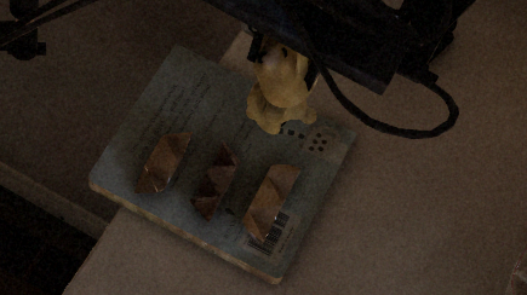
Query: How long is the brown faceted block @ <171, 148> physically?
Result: approximately 0.059 m
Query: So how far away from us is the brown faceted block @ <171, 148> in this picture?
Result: approximately 0.838 m
